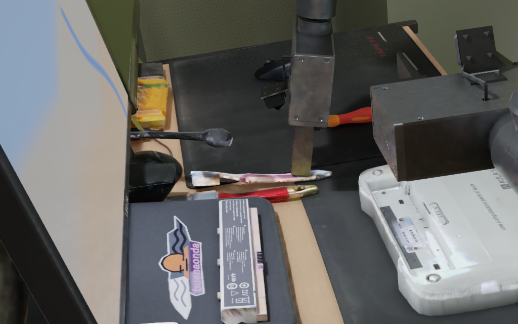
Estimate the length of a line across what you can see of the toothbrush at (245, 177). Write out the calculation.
Real span ≈ 16.9 cm
Edges: (191, 178), (327, 177)
Span in the image = sqrt((327 - 191)^2 + (178 - 177)^2) = 136 px
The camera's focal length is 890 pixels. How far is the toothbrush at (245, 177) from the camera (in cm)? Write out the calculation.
Distance = focal length * real span / span in the image = 890 * 16.9 / 136 = 110.6 cm
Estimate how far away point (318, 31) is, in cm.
99.5
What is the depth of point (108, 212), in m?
0.799
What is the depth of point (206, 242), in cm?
96.1
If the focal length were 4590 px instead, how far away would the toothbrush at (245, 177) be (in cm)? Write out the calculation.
Distance = focal length * real span / span in the image = 4590 * 16.9 / 136 = 570.4 cm
